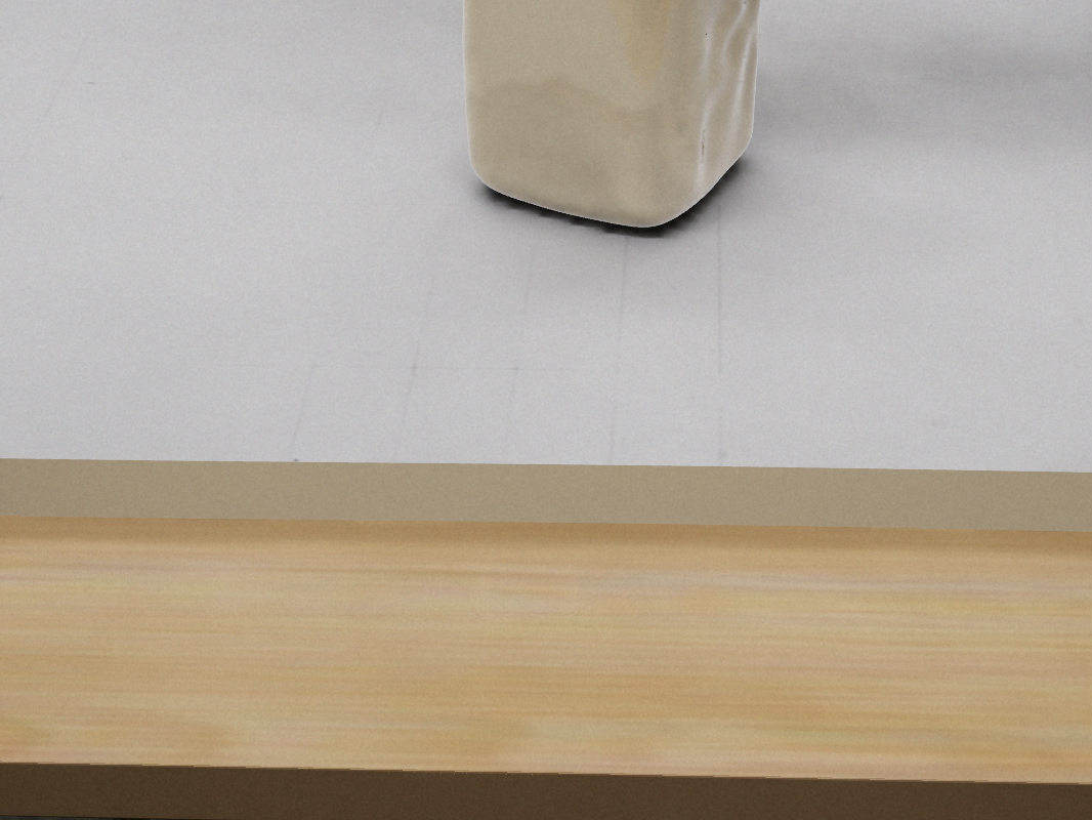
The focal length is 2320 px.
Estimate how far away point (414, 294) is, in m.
0.720
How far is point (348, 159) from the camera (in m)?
0.800
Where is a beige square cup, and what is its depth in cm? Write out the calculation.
Location: (596, 12)
Edges: (463, 28), (759, 28)
Span in pixels = 759 - 463 = 296 px
Real span ≈ 9.8 cm
Depth = focal length * real span / span in pixels = 2320 * 9.8 / 296 = 76.8 cm
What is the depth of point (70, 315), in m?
0.707
